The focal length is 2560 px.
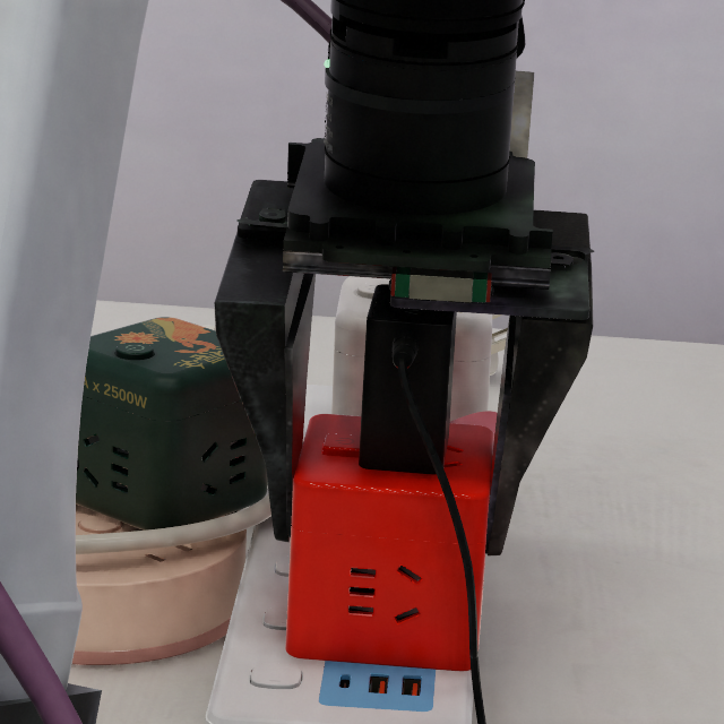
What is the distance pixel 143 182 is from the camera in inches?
49.76

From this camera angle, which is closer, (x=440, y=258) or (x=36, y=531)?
(x=36, y=531)

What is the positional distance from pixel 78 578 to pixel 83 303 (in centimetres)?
36.0

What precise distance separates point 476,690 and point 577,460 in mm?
285

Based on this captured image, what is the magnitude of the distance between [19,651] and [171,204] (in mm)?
831

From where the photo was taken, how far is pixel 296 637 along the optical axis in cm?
78.8

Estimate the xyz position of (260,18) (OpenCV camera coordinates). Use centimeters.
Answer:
(-4.9, -16.5, 123.1)

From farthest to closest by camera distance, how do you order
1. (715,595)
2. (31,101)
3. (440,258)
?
(715,595)
(440,258)
(31,101)

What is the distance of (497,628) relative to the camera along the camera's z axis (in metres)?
0.89

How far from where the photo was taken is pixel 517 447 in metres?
0.77

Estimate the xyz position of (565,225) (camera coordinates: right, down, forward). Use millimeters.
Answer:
(66, -44, 833)

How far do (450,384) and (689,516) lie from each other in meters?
0.24

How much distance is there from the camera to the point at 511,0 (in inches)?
29.77

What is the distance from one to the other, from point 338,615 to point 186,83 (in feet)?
1.69

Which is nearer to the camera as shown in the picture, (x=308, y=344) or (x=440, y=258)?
(x=440, y=258)

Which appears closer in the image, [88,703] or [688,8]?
[88,703]

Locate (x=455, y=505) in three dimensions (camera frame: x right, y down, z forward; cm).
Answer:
(2.7, 4.2, 75.1)

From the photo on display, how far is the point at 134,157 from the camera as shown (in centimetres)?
126.0

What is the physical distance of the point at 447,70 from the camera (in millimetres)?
751

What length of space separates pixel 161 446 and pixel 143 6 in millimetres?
376

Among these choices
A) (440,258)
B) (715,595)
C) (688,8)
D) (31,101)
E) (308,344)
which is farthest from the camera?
(688,8)

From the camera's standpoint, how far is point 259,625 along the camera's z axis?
2.670 feet

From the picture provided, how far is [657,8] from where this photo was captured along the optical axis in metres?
1.21
